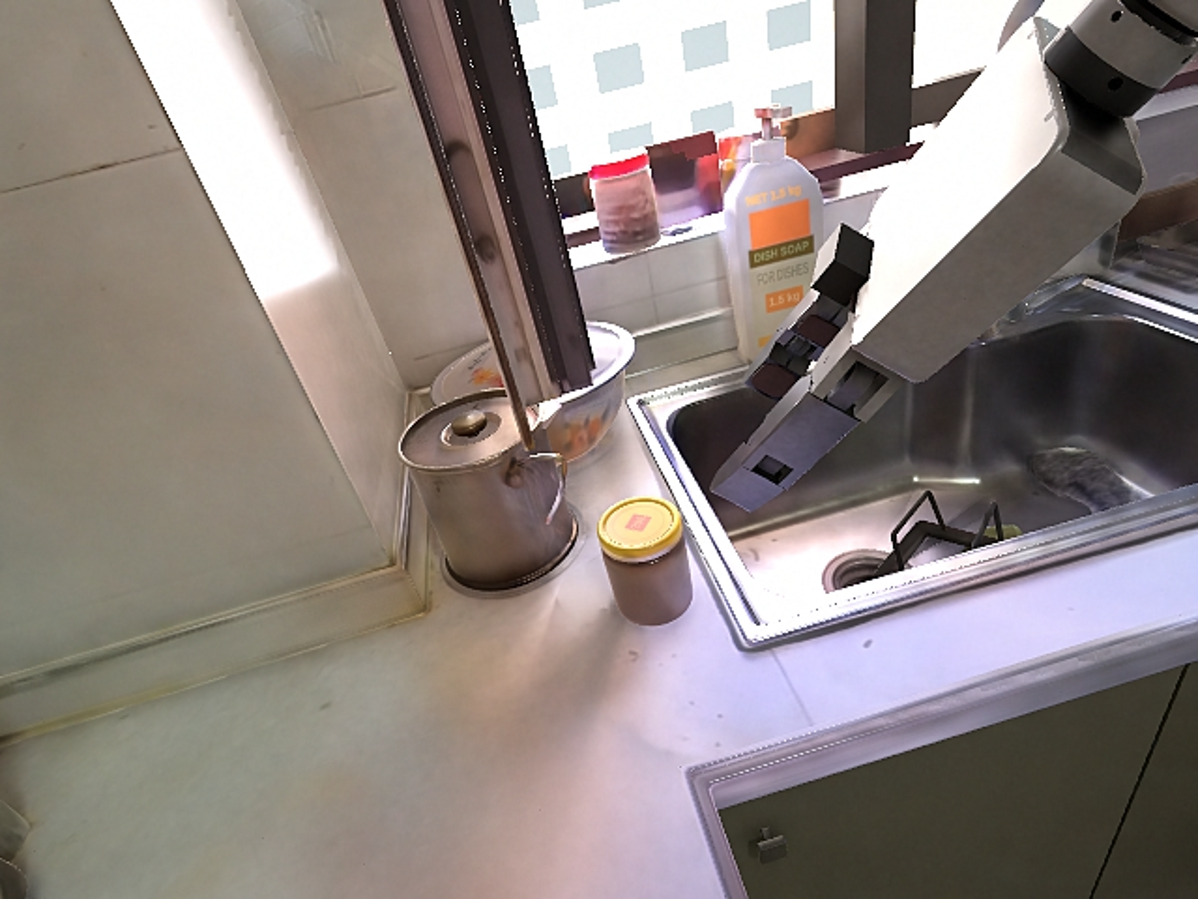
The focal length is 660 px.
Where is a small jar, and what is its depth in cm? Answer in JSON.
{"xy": [637, 583], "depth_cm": 50.3}
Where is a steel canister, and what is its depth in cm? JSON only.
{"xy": [487, 530], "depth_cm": 57.1}
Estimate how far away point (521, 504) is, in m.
0.570
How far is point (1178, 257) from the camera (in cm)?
83.3
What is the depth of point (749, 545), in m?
0.894
